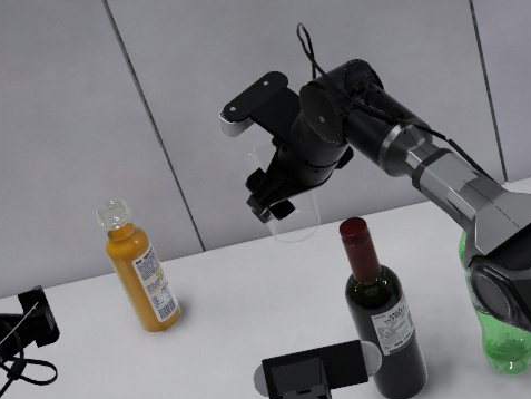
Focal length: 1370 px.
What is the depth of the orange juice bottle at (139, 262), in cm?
165.0
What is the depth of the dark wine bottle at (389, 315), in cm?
146.8
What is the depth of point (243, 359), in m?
1.633
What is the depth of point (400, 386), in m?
1.501
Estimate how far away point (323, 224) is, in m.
1.786
